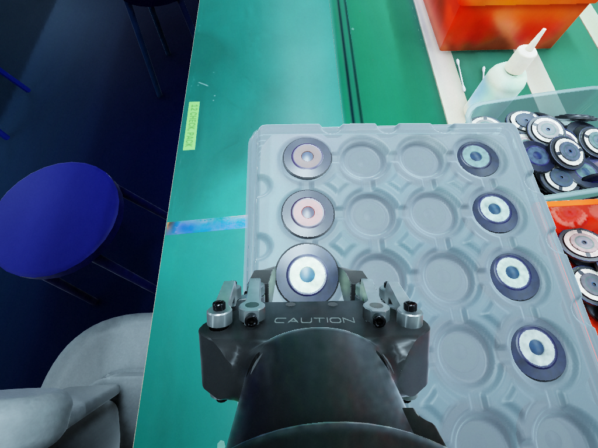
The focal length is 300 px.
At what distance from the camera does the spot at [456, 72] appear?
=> 51.6 centimeters
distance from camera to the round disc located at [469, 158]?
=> 31.0 centimeters
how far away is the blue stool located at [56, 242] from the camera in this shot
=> 71.5 centimeters
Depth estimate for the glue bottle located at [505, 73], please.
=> 40.4 centimeters
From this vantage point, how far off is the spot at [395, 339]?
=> 10.9 centimeters
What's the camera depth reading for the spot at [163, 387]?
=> 33.2 centimeters
